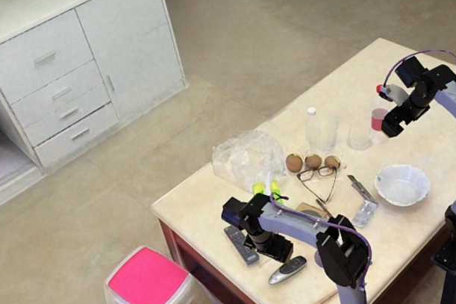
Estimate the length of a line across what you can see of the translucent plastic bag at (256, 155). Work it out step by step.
Real size: about 26.4 cm
Opposite edges: (216, 176), (281, 144)
Size in pixels = sqrt((281 - 216)^2 + (176 - 144)^2) = 72 px
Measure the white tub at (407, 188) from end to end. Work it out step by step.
Real size: about 17.7 cm
Opposite edges: (374, 185), (430, 185)
Size in pixels = 430 - 374 = 56 px
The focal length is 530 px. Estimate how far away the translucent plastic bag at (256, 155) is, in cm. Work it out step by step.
Depth = focal length * real size / size in pixels = 530 * 26.4 / 72 = 194.3 cm
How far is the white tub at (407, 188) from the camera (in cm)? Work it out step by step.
Depth = focal length * real size / size in pixels = 530 * 17.7 / 56 = 167.5 cm
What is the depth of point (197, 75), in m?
3.23
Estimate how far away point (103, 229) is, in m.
2.41
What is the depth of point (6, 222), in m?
2.52
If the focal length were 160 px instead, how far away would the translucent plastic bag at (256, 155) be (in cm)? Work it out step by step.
Depth = focal length * real size / size in pixels = 160 * 26.4 / 72 = 58.7 cm
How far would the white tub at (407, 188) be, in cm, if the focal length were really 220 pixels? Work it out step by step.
Depth = focal length * real size / size in pixels = 220 * 17.7 / 56 = 69.5 cm
